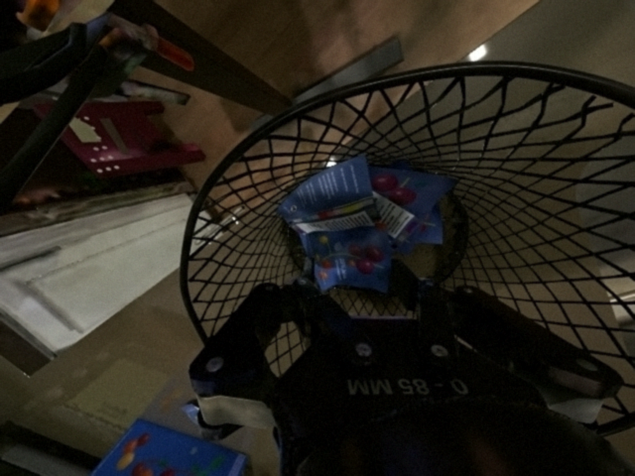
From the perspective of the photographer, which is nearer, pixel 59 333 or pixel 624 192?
pixel 624 192

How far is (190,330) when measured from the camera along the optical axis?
288 millimetres

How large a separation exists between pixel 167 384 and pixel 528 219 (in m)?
0.538

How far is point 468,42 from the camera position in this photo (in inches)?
30.59

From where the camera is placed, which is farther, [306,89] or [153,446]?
[306,89]

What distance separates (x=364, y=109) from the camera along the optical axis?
69 millimetres

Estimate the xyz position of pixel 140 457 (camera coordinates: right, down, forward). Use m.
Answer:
(-0.327, 0.406, 0.381)

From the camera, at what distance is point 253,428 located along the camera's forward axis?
36.1cm

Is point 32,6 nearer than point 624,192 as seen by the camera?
Yes

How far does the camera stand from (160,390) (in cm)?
37.1

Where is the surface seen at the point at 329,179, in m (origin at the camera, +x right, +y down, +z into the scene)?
(0.007, -0.035, 0.124)

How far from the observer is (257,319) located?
0.303ft

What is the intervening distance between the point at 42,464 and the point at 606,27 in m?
1.238

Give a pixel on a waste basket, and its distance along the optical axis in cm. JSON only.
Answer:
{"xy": [405, 76], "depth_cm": 5.8}

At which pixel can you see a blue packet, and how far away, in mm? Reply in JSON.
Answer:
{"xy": [305, 211], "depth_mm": 144}

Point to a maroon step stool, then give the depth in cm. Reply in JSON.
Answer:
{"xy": [110, 146], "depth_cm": 82.9}

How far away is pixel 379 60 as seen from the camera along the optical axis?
2.571ft

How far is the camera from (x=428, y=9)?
764 millimetres

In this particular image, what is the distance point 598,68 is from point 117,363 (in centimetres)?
65.4

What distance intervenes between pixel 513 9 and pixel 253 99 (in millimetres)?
968
